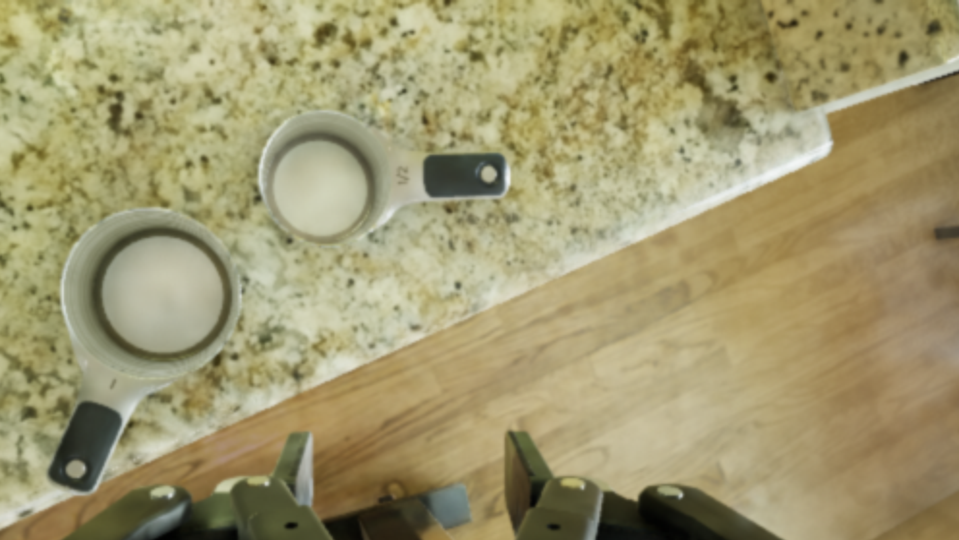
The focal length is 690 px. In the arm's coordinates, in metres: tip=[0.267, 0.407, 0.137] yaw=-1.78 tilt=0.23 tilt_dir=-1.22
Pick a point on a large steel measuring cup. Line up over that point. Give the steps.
Large steel measuring cup: at (157, 279)
Going straight down, the gripper lands at: (324, 375)
Error right in the picture ≈ -0.094 m
Error up in the picture ≈ 0.057 m
Picture right, in the arm's axes = (cos(yaw), sin(yaw)) = (cos(-1.78), sin(-1.78)) = (-0.208, -0.978)
Picture up, in the arm's axes = (-sin(yaw), cos(yaw)) = (0.978, -0.208)
Move = error right * picture right + error up * picture up = -0.094 * (-0.208, -0.978) + 0.057 * (0.978, -0.208) = (0.075, 0.080) m
New position = tip + move = (0.267, 0.407) + (0.075, 0.080) = (0.342, 0.487) m
Length of the move = sqrt(0.075^2 + 0.080^2) = 0.110 m
Already lined up (within 0.02 m)? 0.110 >= 0.02, so no
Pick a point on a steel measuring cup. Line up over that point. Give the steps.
Steel measuring cup: at (362, 184)
Going straight down, the gripper lands at: (324, 375)
Error right in the picture ≈ 0.023 m
Error up in the picture ≈ 0.112 m
Picture right, in the arm's axes = (cos(yaw), sin(yaw)) = (cos(-1.78), sin(-1.78)) = (-0.208, -0.978)
Picture up, in the arm's axes = (-sin(yaw), cos(yaw)) = (0.978, -0.208)
Move = error right * picture right + error up * picture up = 0.023 * (-0.208, -0.978) + 0.112 * (0.978, -0.208) = (0.105, -0.046) m
New position = tip + move = (0.267, 0.407) + (0.105, -0.046) = (0.372, 0.361) m
Length of the move = sqrt(0.105^2 + (-0.046)^2) = 0.115 m
Already lined up (within 0.02 m)? 0.115 >= 0.02, so no
